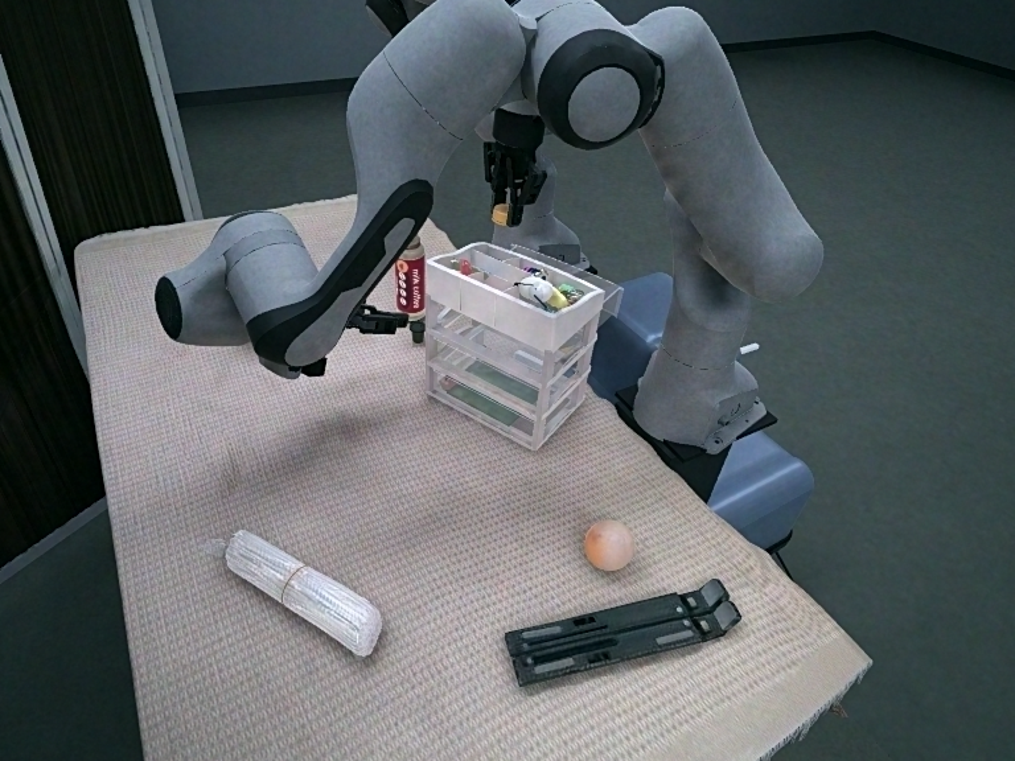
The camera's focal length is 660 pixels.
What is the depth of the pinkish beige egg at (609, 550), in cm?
78.9
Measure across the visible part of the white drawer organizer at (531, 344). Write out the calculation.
Real size ≈ 29.3 cm
Opposite edges: (470, 417), (536, 252)
Size in pixels = √((536 - 470)² + (417 - 252)²) = 178 px
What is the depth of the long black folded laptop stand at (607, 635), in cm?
79.2
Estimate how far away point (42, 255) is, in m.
1.27
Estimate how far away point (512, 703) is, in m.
0.70
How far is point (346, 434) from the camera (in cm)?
98.1
